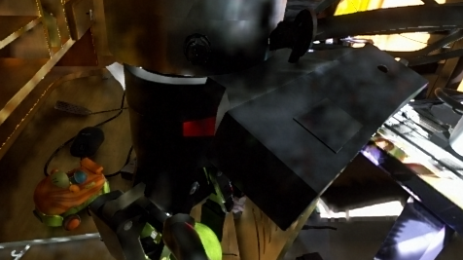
For my lab report, what is the width of the black computer mouse seen at (86, 137) (centimeters)? Format: JSON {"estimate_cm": 5.8}
what is distance of the black computer mouse seen at (86, 137) to the camera
[centimeters] Format: JSON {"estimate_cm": 68.8}
